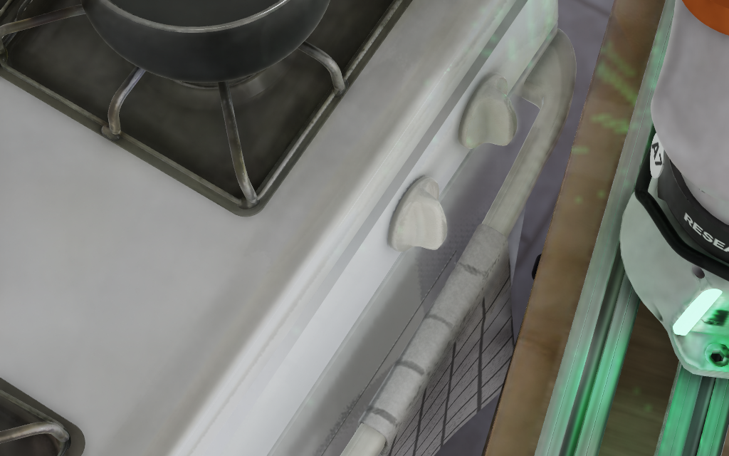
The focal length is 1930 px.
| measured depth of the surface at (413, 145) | 4.2 ft. |
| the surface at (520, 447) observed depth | 4.2 ft. |
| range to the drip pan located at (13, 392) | 3.9 ft. |
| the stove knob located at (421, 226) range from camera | 4.3 ft. |
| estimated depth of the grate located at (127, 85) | 4.0 ft. |
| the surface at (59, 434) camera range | 3.8 ft. |
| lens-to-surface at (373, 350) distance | 4.7 ft. |
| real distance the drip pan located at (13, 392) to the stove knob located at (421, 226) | 1.0 ft. |
